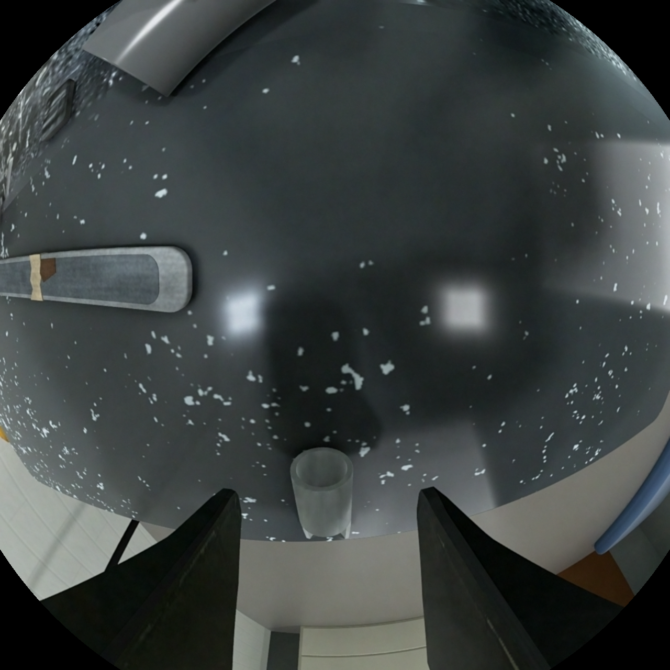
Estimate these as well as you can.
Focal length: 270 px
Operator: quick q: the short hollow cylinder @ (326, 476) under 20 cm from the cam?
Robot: Yes.
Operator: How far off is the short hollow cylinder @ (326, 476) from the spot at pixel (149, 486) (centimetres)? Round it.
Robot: Approx. 10 cm.
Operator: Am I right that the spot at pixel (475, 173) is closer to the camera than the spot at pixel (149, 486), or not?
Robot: Yes.
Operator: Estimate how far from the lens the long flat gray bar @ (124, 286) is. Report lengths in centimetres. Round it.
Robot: Approx. 7 cm.
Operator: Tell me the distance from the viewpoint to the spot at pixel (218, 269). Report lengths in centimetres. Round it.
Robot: Approx. 7 cm.
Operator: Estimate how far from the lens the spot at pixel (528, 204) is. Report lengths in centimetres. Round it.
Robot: Approx. 6 cm.
